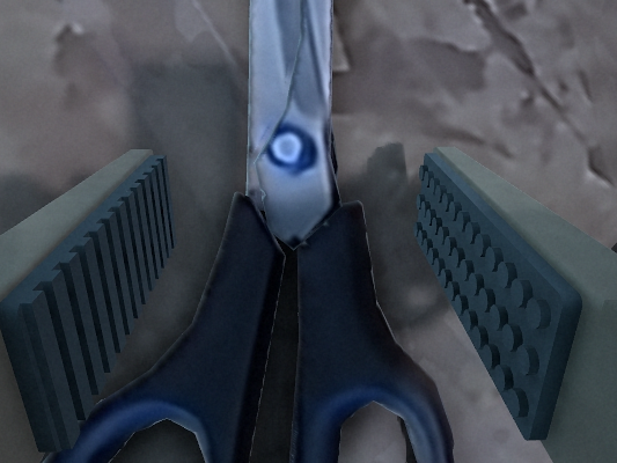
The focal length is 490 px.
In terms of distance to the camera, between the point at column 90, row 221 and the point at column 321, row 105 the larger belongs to the point at column 321, row 105.
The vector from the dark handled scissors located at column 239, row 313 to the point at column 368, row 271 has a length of 0.031 m.
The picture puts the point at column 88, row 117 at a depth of 0.123 m.
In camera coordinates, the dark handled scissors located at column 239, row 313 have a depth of 0.108 m.
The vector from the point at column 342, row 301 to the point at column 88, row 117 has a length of 0.078 m.
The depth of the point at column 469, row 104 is 0.125 m.
